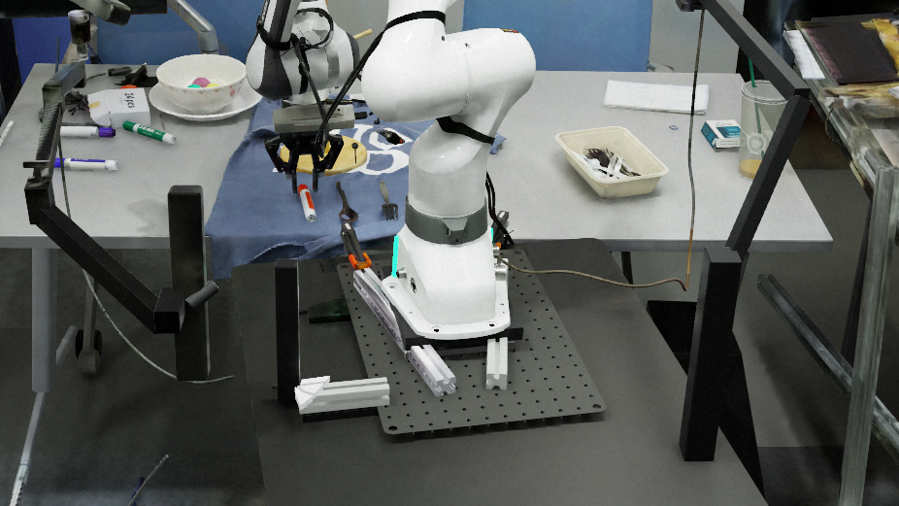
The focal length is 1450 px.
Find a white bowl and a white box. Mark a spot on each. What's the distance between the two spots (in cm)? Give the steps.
White bowl: at (190, 99), depth ≈ 282.2 cm
White box: at (122, 109), depth ≈ 281.5 cm
Offset in the image plane ≈ 13.2 cm
Depth offset = 282.2 − 281.5 = 0.7 cm
Total distance = √(offset in the image plane² + depth offset²) = √(13.2² + 0.7²) = 13.2 cm
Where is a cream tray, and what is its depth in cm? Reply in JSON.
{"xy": [614, 138], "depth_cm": 280.6}
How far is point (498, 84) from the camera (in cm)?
197.3
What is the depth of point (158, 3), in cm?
290.3
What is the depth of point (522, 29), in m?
3.42
